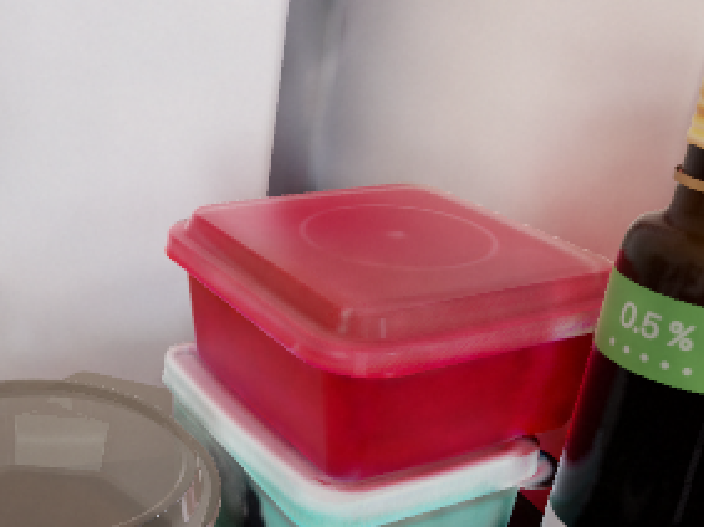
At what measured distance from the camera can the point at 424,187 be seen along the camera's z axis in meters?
0.450

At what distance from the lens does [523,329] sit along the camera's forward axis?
0.333 m

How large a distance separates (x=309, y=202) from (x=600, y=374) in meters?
0.151

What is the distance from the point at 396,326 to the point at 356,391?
0.080 feet

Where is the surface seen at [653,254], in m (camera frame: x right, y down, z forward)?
(0.085, -0.002, 0.292)

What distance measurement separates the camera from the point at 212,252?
1.208 feet

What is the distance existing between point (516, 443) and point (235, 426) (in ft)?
0.340

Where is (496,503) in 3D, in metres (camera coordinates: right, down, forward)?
(0.053, 0.089, 0.372)

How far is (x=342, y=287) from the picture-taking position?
32.6 centimetres

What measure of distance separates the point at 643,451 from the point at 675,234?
64mm

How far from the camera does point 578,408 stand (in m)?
0.322

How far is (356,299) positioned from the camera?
0.317 meters

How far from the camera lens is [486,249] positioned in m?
0.375

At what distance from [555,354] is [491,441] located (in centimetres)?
3.9

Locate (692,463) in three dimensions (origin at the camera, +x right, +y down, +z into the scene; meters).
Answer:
(0.099, 0.059, 0.299)

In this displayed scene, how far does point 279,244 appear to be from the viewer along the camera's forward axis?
36.0 cm

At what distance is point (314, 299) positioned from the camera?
31.9cm
